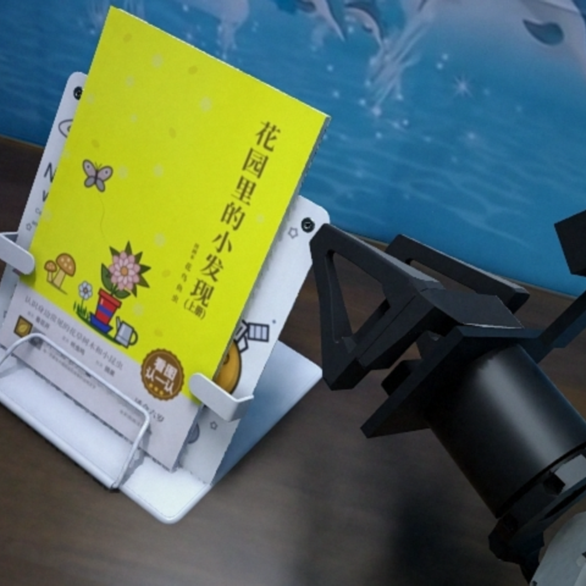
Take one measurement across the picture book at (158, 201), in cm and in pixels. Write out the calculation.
Real size ≈ 21.6 cm
Opposite edges: (86, 366), (221, 61)
Size in the image = √((221 - 86)² + (366 - 61)²) = 334 px
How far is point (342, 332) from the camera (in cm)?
34.3
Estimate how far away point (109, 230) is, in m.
0.471
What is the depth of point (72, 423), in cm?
48.5
